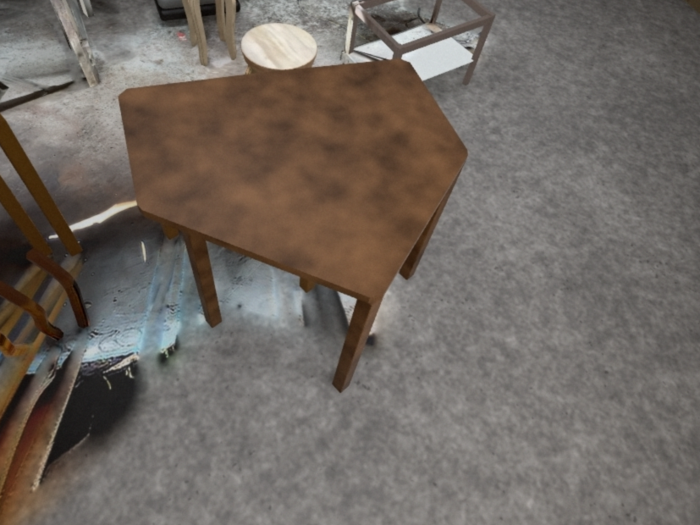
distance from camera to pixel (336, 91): 1.66 m
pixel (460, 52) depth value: 2.87 m
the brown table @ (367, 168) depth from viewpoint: 1.49 m
